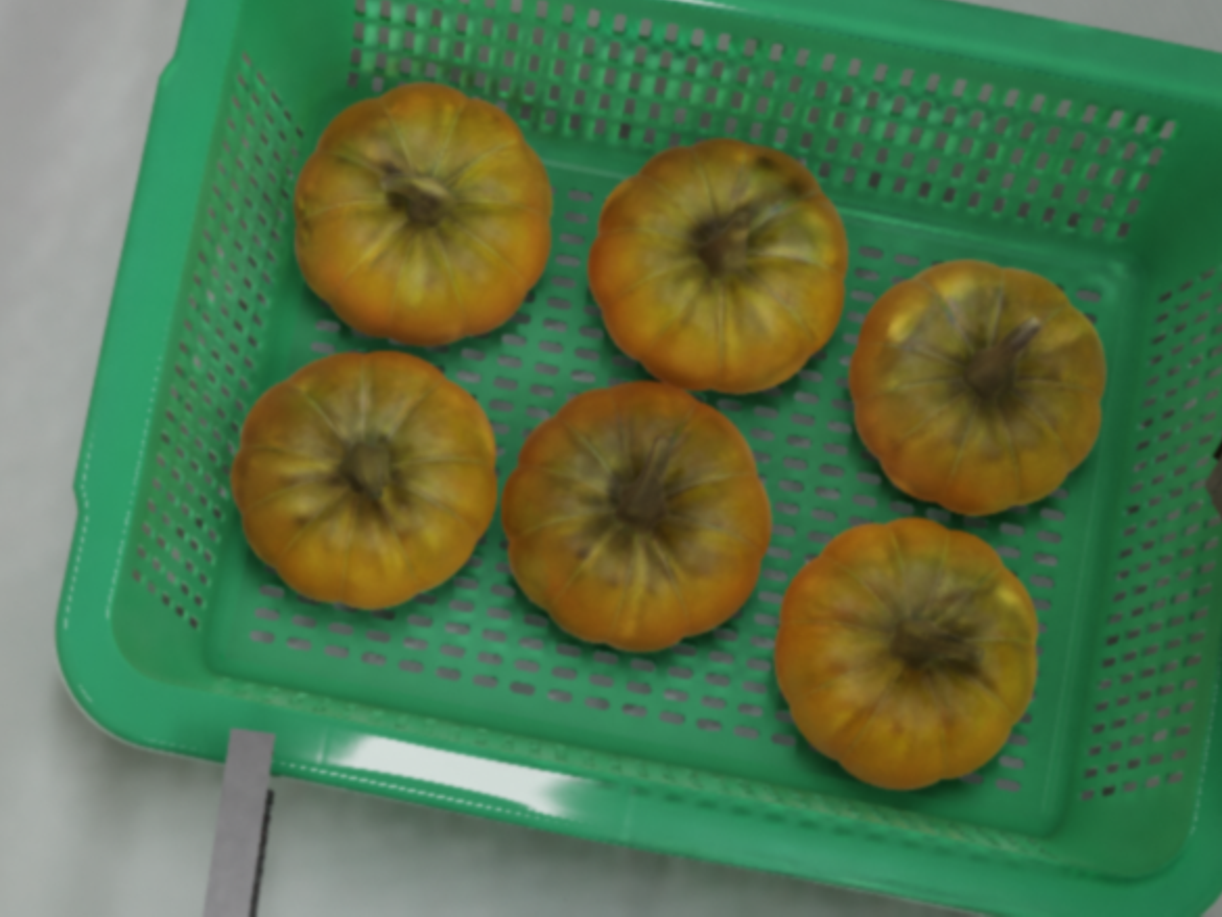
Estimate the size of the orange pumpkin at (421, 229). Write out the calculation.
Physical size ≈ 8.2 cm
Endpoints: (421, 81), (421, 346)
Size in pixels = 346 - 81 = 265 px
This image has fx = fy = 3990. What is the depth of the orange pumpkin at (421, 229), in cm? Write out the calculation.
Distance from the camera = focal length · physical size / size in pixels = 3990 · 8.2 / 265 = 123.5 cm
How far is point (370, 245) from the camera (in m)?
1.212
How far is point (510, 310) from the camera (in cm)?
122.6
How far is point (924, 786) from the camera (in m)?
1.198
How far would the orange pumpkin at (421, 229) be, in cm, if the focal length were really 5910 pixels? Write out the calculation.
Distance from the camera = focal length · physical size / size in pixels = 5910 · 8.2 / 265 = 182.9 cm
